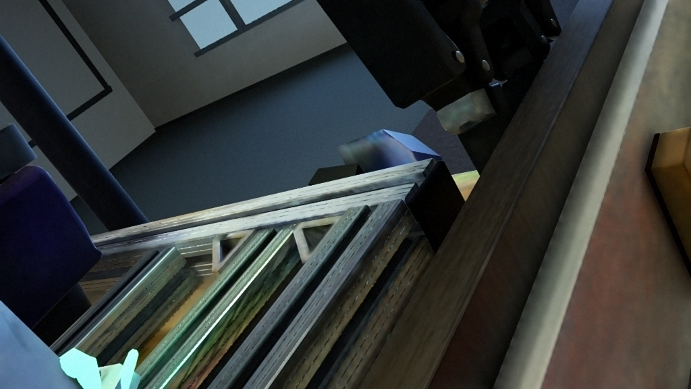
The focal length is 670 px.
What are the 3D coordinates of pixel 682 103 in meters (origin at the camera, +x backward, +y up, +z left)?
(-0.291, 0.039, -0.146)

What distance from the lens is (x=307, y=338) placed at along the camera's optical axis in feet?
0.885

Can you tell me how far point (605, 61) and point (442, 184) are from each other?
0.108 meters

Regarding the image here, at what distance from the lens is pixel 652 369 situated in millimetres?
209

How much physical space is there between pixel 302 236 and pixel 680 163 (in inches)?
7.62

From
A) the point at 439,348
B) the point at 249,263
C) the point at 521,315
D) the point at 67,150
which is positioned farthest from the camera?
the point at 67,150

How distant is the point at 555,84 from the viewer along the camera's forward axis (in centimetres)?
24.4

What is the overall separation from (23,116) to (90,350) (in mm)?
306

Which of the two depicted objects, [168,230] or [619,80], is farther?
[168,230]

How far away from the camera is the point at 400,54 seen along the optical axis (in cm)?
23.1

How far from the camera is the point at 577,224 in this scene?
0.657ft

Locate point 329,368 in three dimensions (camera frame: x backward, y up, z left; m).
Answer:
(-0.288, -0.074, 0.007)

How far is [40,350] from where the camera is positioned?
0.254m

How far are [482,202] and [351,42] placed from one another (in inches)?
3.04

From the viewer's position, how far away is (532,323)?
0.175 meters

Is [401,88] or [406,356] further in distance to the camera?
[401,88]

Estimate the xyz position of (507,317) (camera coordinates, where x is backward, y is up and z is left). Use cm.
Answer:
(-17.5, -3.2, -4.2)

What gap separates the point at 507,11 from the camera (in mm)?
284

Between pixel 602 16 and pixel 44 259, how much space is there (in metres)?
0.383

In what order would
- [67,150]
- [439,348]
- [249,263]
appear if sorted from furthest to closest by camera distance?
[67,150], [249,263], [439,348]

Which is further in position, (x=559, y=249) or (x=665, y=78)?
(x=665, y=78)

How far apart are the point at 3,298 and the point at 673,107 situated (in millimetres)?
408

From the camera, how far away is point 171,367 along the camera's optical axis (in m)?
0.317
